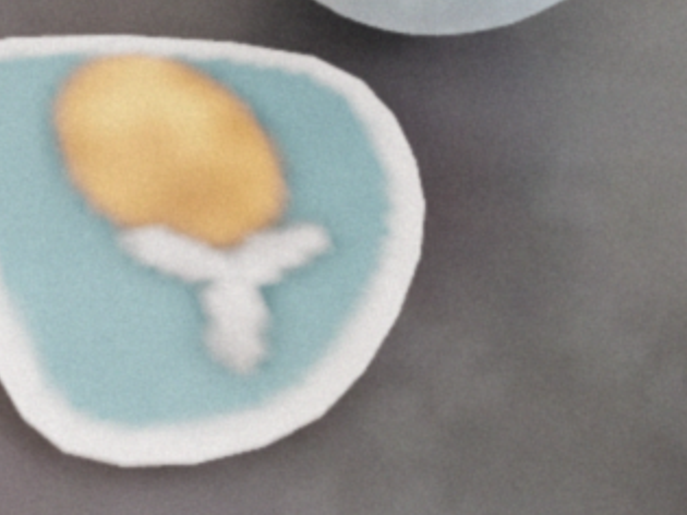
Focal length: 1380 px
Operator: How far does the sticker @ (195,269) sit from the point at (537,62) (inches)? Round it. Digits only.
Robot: 2
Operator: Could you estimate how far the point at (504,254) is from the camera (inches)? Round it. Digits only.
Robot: 6
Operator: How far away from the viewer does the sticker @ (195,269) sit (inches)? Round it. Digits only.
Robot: 5
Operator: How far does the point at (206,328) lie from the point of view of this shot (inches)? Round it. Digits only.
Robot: 5
